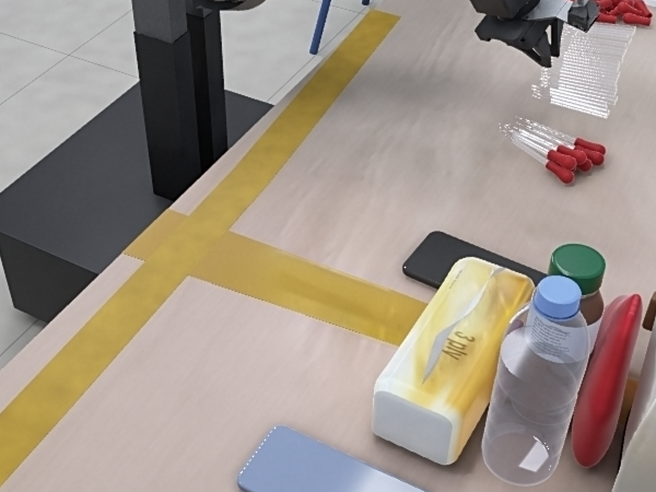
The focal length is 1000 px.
Would the yellow tissue box @ (445,354) be more than 49 cm from the camera in this shot?
A) Yes B) No
Answer:
A
Estimate the real-world distance between the clear water bottle @ (542,367) and the surface at (324,13).
A) 296 cm B) 208 cm C) 146 cm
Answer:
B
Roughly how far is the red pouch @ (602,399) from the surface at (472,156) in the actual scene?
A) 29 cm B) 115 cm C) 73 cm D) 46 cm
Answer:
D
Would you say the surface at (516,85) sits under 60 cm away from the camera?
A) No B) Yes
Answer:
A
Is the clear water bottle @ (542,367) in excess of 110 cm from the lens?
A) No B) Yes
Answer:
A
